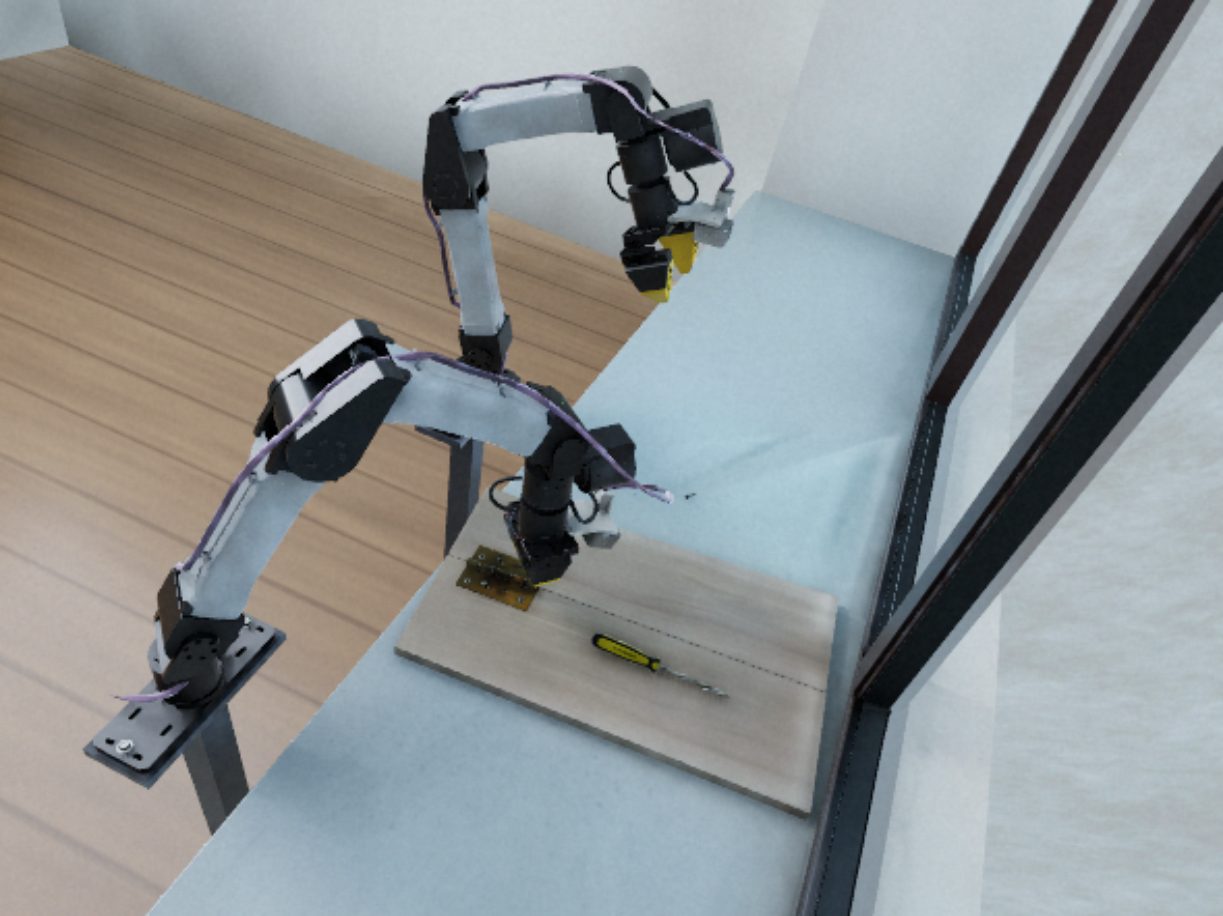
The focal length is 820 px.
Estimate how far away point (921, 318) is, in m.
1.858
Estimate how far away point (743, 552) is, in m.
1.208
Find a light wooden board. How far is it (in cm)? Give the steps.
Pixel: (770, 635)
Edge pixels: (446, 556), (824, 709)
Apparent span = √((824 − 446)² + (709 − 556)²) = 408 px
True span ≈ 52.0 cm
Distance = focal length × true span ÷ apparent span = 820 × 52.0 ÷ 408 = 104.5 cm
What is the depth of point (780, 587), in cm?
114.5
